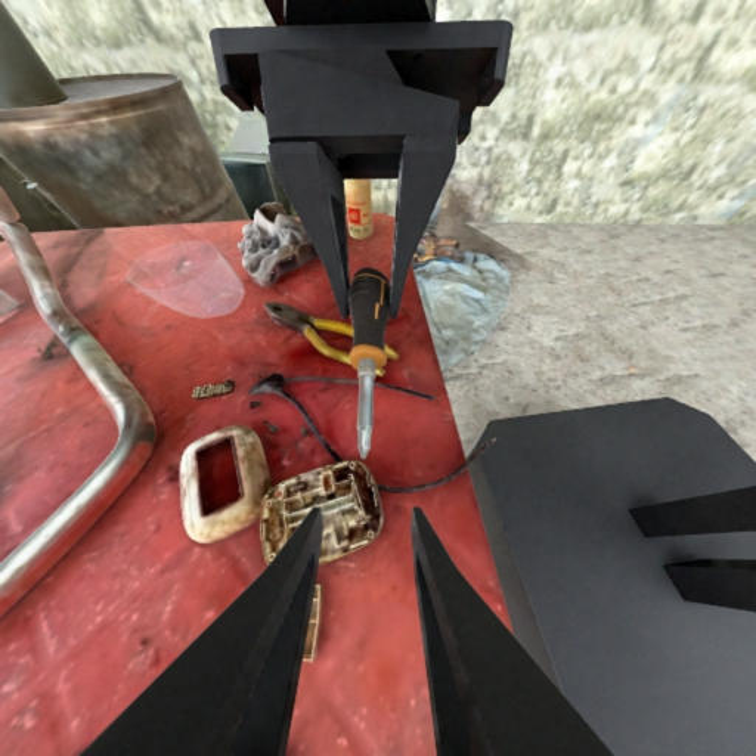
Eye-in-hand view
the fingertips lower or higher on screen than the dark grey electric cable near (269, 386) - lower
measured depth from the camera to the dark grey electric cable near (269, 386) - 9.9 inches
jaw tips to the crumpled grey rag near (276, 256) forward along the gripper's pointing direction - 11.8 inches
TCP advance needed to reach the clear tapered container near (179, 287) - 7.7 inches
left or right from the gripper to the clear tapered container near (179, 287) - left
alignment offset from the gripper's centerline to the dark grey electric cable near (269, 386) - left by 4.0 inches, then down by 0.5 inches
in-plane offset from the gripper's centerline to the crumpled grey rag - left by 5.1 inches, then up by 4.2 inches
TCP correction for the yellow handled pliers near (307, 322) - left by 3.0 inches, then up by 1.4 inches
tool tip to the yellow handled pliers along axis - 8.8 inches
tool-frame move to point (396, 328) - right by 1.0 inches, then up by 1.1 inches, then forward by 8.9 inches
